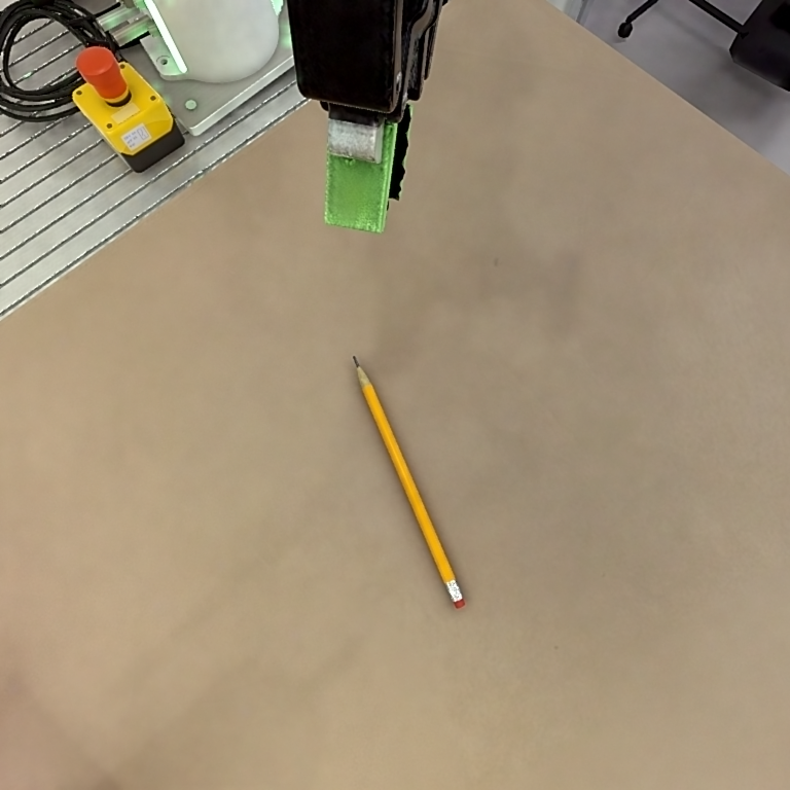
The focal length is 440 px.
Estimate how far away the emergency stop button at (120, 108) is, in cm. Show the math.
True span: about 7.6 cm
Opposite edges: (96, 129), (148, 84)
Apparent span = sqrt((148 - 96)^2 + (129 - 84)^2) = 69 px
Distance = focal length * true span / apparent span = 440 * 7.6 / 69 = 48.5 cm
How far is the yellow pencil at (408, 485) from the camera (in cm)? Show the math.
True span: about 18.3 cm
Opposite edges: (353, 356), (461, 607)
Apparent span = sqrt((461 - 353)^2 + (607 - 356)^2) = 273 px
Distance = focal length * true span / apparent span = 440 * 18.3 / 273 = 29.5 cm
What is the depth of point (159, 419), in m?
0.312
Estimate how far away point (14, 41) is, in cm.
57.6
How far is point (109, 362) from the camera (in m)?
0.323
